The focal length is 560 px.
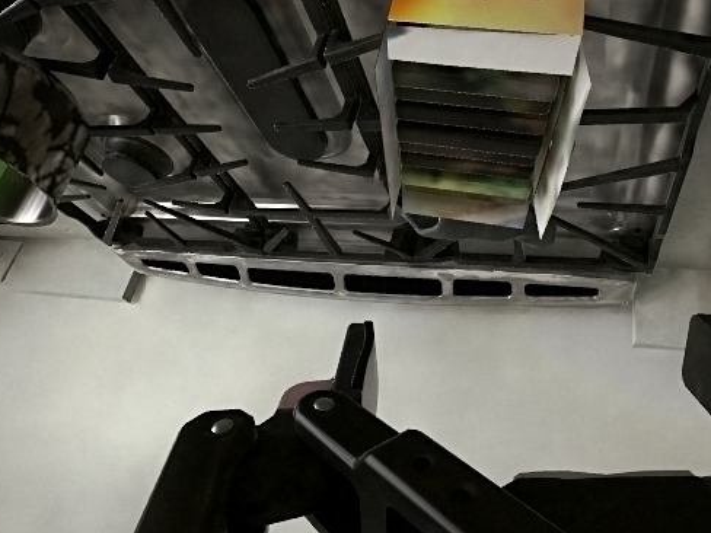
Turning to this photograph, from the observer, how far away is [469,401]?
0.69 meters

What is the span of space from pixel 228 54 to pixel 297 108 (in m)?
0.08

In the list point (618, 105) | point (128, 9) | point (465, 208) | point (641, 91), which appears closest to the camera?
point (465, 208)

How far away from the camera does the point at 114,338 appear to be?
2.985 ft

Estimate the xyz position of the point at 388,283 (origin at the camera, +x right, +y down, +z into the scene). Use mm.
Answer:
(45, 22, 735)

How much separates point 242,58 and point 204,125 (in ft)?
0.24

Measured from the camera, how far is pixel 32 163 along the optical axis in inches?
19.33

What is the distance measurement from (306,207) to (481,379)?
30.7 centimetres

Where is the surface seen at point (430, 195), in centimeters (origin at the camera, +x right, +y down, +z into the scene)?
(5.0, -4.7, 36.6)

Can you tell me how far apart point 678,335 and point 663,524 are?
0.65m

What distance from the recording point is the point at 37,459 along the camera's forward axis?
0.85 metres

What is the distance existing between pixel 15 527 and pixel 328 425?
0.90m

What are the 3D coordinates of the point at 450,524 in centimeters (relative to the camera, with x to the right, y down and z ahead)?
(1.3, 3.5, 7.5)

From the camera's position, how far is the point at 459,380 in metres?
0.71

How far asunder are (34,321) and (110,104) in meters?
0.48

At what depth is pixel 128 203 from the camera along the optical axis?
2.879 ft

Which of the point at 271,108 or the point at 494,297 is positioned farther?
the point at 494,297

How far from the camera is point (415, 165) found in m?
0.34

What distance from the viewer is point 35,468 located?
0.84 meters

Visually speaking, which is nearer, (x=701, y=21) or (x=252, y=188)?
(x=701, y=21)

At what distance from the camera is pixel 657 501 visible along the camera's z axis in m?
0.09

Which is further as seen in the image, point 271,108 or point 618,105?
point 271,108

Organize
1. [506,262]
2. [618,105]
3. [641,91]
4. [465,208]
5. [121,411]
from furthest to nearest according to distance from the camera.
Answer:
[121,411] > [506,262] > [618,105] > [641,91] > [465,208]
